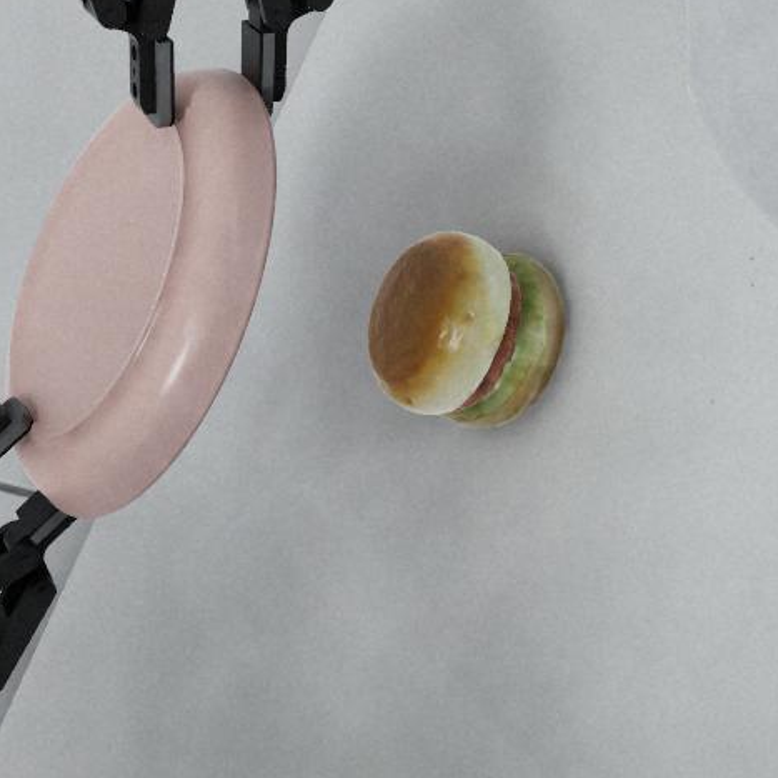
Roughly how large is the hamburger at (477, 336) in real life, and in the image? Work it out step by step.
True span ≈ 8.9 cm
Edges: (374, 298), (556, 366)
Span in the image = sqrt((556 - 374)^2 + (366 - 298)^2) = 194 px
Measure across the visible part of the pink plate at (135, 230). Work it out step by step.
True span ≈ 19.2 cm
Edges: (65, 512), (213, 68)
Span in the image = sqrt((213 - 65)^2 + (512 - 68)^2) = 468 px
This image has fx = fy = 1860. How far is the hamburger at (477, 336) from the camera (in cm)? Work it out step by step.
Depth = focal length * true span / span in the image = 1860 * 8.9 / 194 = 85.3 cm
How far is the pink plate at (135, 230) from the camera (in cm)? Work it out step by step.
Depth = focal length * true span / span in the image = 1860 * 19.2 / 468 = 76.3 cm
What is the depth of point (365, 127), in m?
1.050
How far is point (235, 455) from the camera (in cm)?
106.3
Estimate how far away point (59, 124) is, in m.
1.105
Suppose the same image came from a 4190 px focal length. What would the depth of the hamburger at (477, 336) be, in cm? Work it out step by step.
Depth = focal length * true span / span in the image = 4190 * 8.9 / 194 = 192.2 cm
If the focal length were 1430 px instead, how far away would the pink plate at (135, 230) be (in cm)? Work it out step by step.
Depth = focal length * true span / span in the image = 1430 * 19.2 / 468 = 58.7 cm
